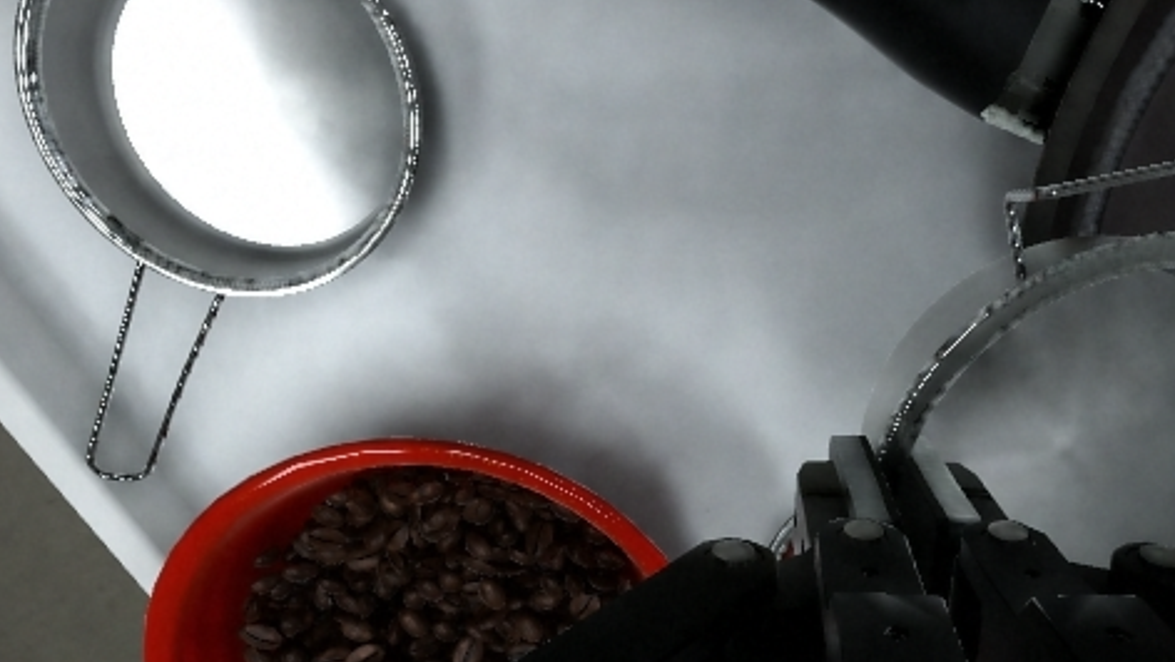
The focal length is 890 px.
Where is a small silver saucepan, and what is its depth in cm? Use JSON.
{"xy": [200, 16], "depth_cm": 23.8}
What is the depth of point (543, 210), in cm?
26.0
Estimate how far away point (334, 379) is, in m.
0.278
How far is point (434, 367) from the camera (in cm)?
27.8
